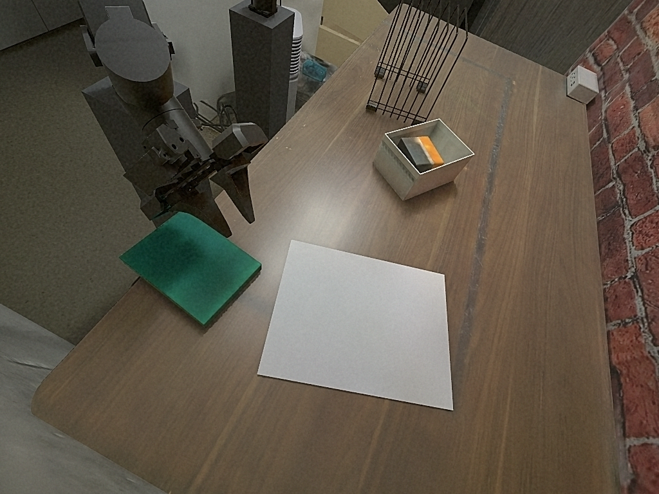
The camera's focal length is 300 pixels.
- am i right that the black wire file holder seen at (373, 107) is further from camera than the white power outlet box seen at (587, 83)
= no
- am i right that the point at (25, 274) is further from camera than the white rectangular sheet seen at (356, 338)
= yes
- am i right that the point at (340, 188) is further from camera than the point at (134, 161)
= no
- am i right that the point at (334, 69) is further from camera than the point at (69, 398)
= yes
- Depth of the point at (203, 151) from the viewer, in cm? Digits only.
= 35.7
